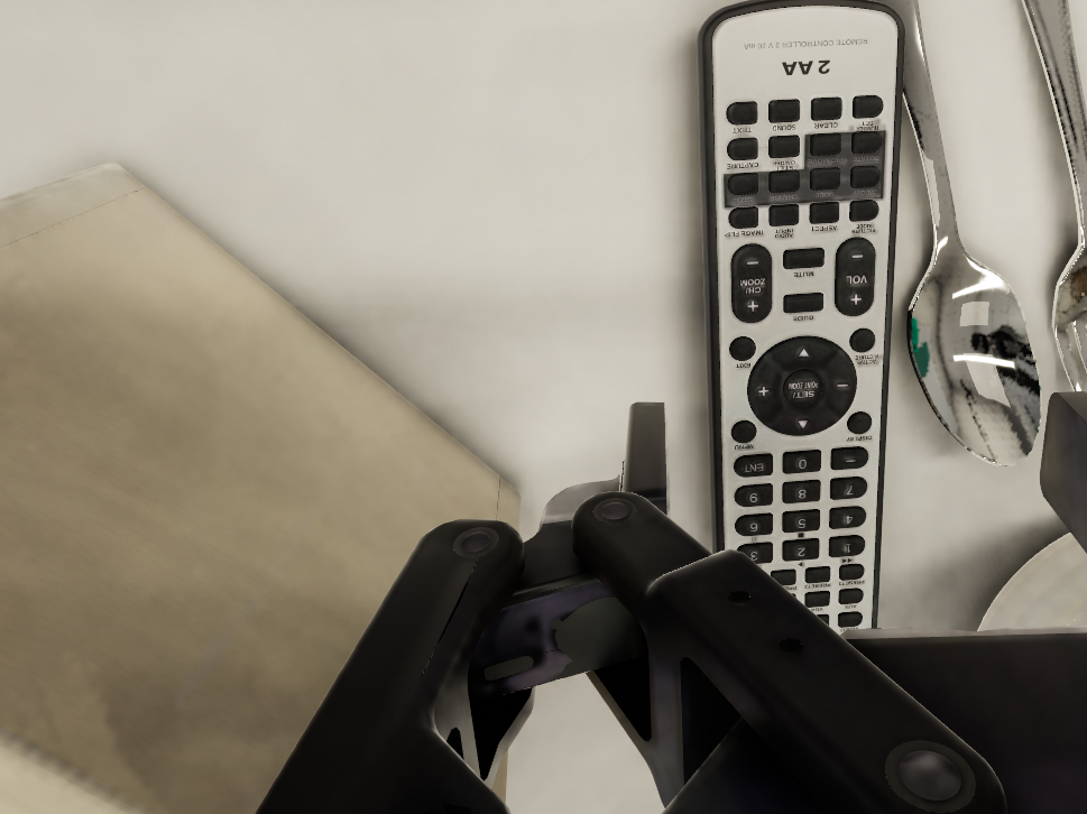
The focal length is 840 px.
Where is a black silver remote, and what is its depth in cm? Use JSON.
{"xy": [780, 351], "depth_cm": 22.7}
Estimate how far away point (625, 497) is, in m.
0.119
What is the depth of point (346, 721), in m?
0.082
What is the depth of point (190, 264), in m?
0.201
